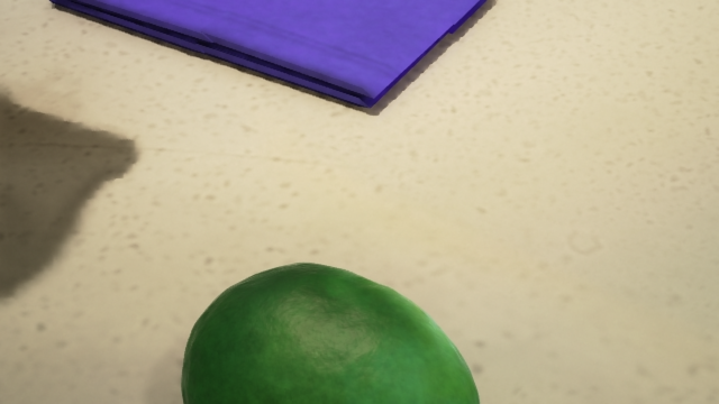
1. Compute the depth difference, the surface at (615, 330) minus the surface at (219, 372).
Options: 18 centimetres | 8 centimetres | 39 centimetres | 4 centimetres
8 centimetres
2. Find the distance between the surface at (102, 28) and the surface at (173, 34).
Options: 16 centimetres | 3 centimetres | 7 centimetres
3 centimetres
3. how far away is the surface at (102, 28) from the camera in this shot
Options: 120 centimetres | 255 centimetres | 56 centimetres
56 centimetres
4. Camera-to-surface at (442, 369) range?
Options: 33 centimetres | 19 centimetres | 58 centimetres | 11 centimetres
33 centimetres
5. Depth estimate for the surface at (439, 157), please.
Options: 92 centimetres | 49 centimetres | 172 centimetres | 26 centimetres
49 centimetres
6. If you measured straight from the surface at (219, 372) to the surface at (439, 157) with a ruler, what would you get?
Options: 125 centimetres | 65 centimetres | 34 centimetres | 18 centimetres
18 centimetres
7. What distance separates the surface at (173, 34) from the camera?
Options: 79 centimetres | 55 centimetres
55 centimetres
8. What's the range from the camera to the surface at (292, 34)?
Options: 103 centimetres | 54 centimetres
54 centimetres
